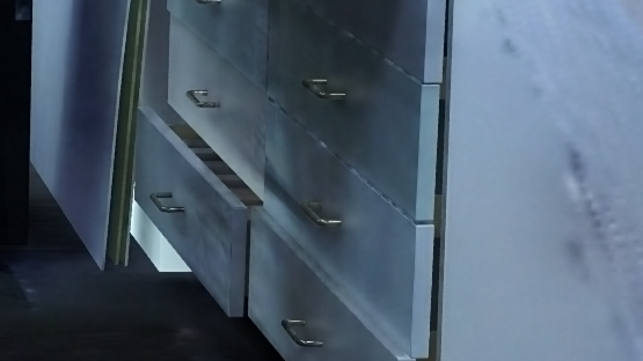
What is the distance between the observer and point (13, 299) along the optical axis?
14.964 ft

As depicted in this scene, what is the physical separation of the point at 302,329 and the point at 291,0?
16.12 inches

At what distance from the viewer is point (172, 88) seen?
4.67 meters

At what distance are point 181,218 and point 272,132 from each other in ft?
1.49

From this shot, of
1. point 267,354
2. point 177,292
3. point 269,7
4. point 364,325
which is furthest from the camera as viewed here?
point 177,292

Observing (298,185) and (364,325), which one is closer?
(364,325)

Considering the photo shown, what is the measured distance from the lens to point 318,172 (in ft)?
11.99

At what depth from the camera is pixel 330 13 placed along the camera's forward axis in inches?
141.71

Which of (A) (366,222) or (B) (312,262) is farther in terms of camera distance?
(B) (312,262)

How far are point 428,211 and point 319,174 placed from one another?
1.516ft

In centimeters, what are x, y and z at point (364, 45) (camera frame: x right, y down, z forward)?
(4.6, -14.6, 342.7)

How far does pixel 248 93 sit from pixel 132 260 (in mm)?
816

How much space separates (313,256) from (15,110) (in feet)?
3.62

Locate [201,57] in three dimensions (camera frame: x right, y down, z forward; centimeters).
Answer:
(-16.9, -17.3, 443.0)

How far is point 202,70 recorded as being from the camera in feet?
14.50

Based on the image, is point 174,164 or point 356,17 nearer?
point 356,17

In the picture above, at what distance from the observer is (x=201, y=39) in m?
4.43

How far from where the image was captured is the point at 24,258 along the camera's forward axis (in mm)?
4831

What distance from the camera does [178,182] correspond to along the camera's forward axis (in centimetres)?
434.8

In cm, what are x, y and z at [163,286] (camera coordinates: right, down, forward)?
(-23.3, 15.7, 467.9)

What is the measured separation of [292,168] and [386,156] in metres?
0.48

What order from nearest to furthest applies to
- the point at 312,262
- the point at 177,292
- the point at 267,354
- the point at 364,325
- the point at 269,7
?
the point at 364,325 < the point at 312,262 < the point at 269,7 < the point at 267,354 < the point at 177,292

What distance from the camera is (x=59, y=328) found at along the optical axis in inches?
173.16
